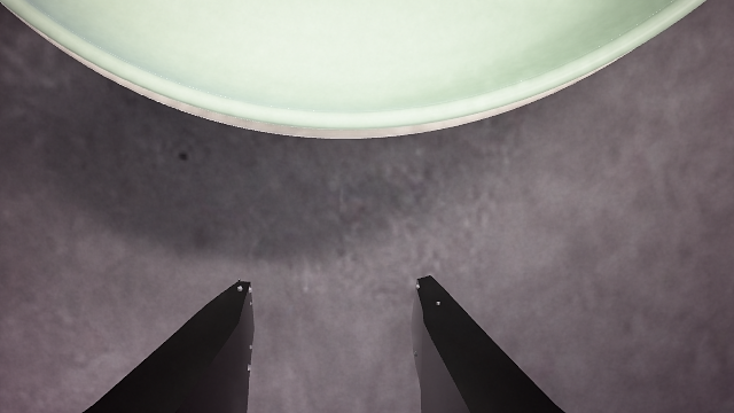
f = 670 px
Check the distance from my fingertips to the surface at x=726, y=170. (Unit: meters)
0.123 m
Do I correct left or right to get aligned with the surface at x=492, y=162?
right
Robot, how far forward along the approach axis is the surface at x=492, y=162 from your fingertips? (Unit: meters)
0.074 m
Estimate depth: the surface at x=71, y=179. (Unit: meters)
0.195 m
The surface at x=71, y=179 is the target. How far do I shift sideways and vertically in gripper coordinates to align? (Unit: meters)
left by 0.081 m, down by 0.016 m
